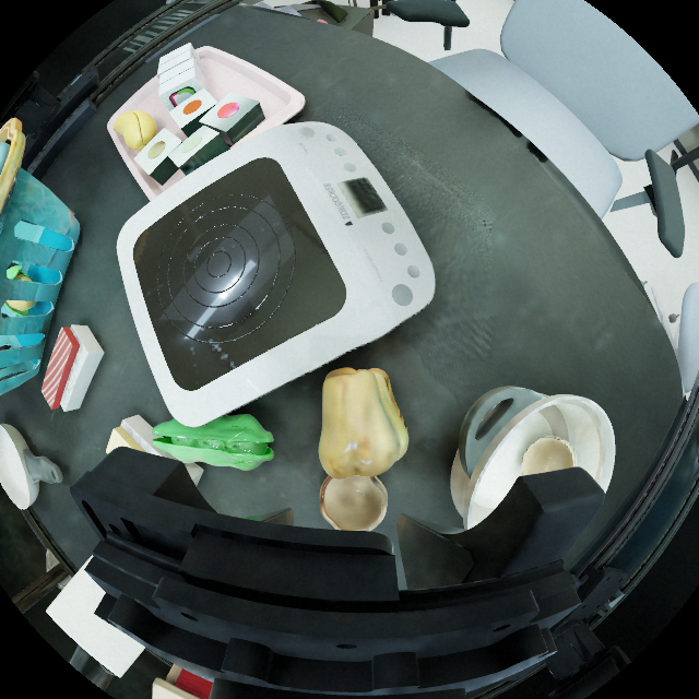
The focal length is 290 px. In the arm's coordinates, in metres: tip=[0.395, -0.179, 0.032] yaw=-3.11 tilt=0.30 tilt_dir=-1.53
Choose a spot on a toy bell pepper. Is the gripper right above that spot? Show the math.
Toy bell pepper: pixel (358, 448)
Where the gripper would land: (347, 487)
Gap right in the picture ≈ 0.004 m
Gap up in the picture ≈ 0.045 m
Picture right, in the arm's axes = (cos(yaw), sin(yaw)) = (cos(-3.11), sin(-3.11)) = (-1.000, -0.032)
Picture up, in the arm's axes = (-sin(yaw), cos(yaw)) = (0.032, -1.000)
Move = gap right * picture right + gap up * picture up = 0.004 * (-1.000, -0.032) + 0.045 * (0.032, -1.000) = (-0.003, -0.045) m
New position = tip + move = (0.395, -0.179) + (-0.003, -0.045) = (0.392, -0.224) m
Length of the move = sqrt((-0.003)^2 + (-0.045)^2) = 0.045 m
Lined up (within 0.02 m)? 0.045 >= 0.02, so no
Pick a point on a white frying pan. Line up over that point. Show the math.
White frying pan: pixel (48, 469)
Where the gripper would land: (347, 487)
Gap right in the picture ≈ -0.306 m
Gap up in the picture ≈ -0.044 m, ignoring height (the point only appears above the landing spot because of the viewpoint)
Picture right, in the arm's axes = (cos(yaw), sin(yaw)) = (cos(-3.11), sin(-3.11)) = (-1.000, -0.032)
Picture up, in the arm's axes = (-sin(yaw), cos(yaw)) = (0.032, -1.000)
Move = gap right * picture right + gap up * picture up = -0.306 * (-1.000, -0.032) + (-0.044) * (0.032, -1.000) = (0.305, 0.054) m
New position = tip + move = (0.395, -0.179) + (0.305, 0.054) = (0.700, -0.125) m
Length of the move = sqrt(0.305^2 + 0.054^2) = 0.310 m
Already lined up (within 0.02 m)? 0.310 >= 0.02, so no
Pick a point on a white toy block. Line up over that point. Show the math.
White toy block: pixel (174, 93)
Where the gripper would land: (347, 487)
Gap right in the picture ≈ -0.163 m
Gap up in the picture ≈ 0.307 m
Picture right, in the arm's axes = (cos(yaw), sin(yaw)) = (cos(-3.11), sin(-3.11)) = (-1.000, -0.032)
Picture up, in the arm's axes = (-sin(yaw), cos(yaw)) = (0.032, -1.000)
Move = gap right * picture right + gap up * picture up = -0.163 * (-1.000, -0.032) + 0.307 * (0.032, -1.000) = (0.173, -0.302) m
New position = tip + move = (0.395, -0.179) + (0.173, -0.302) = (0.568, -0.481) m
Length of the move = sqrt(0.173^2 + (-0.302)^2) = 0.348 m
Already lined up (within 0.02 m)? 0.348 >= 0.02, so no
